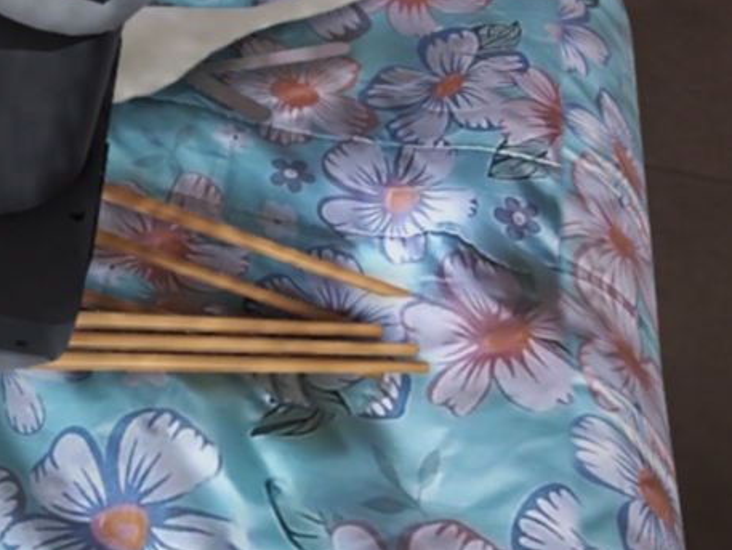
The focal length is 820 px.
### Check if pixel (x=556, y=146) is closer to camera than the chopstick near (x=136, y=321). Reply YES or NO.
NO.

### distance from camera to the metal spoon near (x=308, y=55)? Give it in cm. A rough figure will do. Just the number.
38

### Is it the case that pixel (x=112, y=311) lies farther from the camera than the white rice paddle near (x=178, y=45)? Reply YES or NO.
NO.

### How far away from the viewer does pixel (x=103, y=366) sit? Give it in cm. A rough figure will do. Just the number.
26

### i need the depth for pixel (x=333, y=8)
Give it in cm. A rough figure will do. Just the number.
41

